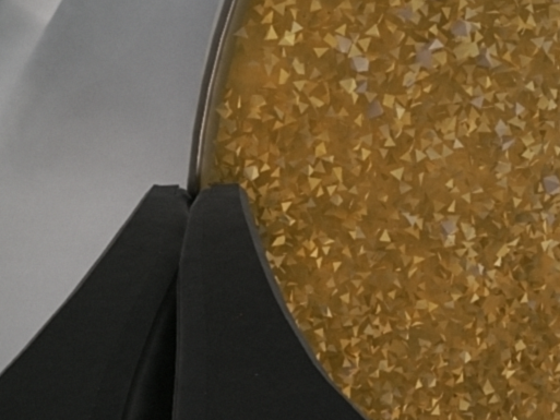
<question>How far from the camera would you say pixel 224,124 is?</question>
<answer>From the lens, pixel 224,124 is about 0.102 m away.</answer>
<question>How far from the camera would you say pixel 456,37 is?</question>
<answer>From the lens, pixel 456,37 is about 0.103 m away.</answer>
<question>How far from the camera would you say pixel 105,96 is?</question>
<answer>From the lens, pixel 105,96 is about 0.201 m away.</answer>
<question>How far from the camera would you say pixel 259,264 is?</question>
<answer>From the lens, pixel 259,264 is about 0.085 m away.</answer>
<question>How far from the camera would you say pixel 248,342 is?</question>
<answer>From the lens, pixel 248,342 is about 0.075 m away.</answer>
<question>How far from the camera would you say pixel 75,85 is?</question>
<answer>From the lens, pixel 75,85 is about 0.198 m away.</answer>
